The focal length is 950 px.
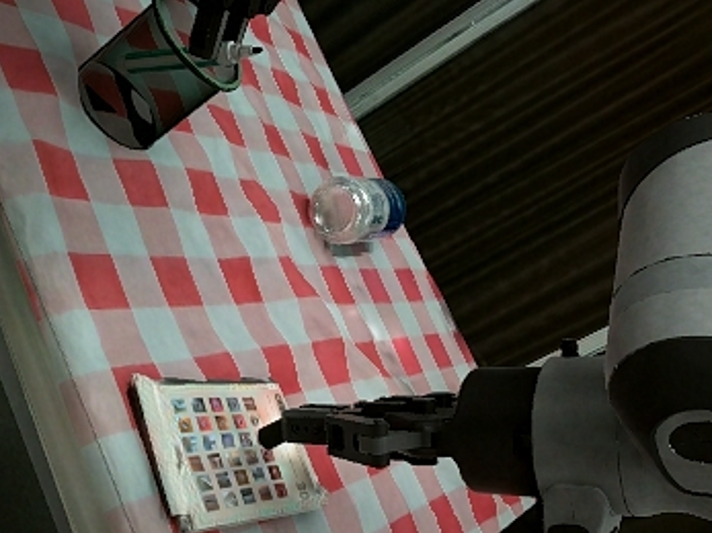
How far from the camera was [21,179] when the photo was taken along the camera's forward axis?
0.602 metres

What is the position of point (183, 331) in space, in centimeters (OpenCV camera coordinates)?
(-12.2, 4.6, 67.0)

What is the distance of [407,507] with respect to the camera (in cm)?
80.2

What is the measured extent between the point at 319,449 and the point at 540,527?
9.58 inches

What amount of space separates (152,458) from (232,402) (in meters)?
0.090

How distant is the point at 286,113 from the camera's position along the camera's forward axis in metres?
0.993

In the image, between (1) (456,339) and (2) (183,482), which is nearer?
(2) (183,482)

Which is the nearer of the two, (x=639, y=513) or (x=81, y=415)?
(x=639, y=513)

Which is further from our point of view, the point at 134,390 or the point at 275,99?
the point at 275,99

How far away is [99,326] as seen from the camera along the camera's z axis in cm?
59.9

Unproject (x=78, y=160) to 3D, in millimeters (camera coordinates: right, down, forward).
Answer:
(-194, -74, 666)

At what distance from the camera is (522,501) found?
1.017 meters

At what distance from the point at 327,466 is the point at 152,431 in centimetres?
19.7

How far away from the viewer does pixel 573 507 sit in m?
0.505

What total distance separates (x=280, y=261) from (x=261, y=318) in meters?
0.076

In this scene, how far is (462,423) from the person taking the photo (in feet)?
1.753

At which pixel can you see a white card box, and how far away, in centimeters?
(187, 460), 59.2 centimeters

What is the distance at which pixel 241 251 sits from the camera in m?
0.780

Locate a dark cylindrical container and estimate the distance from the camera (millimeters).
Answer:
(156, 80), 674 millimeters
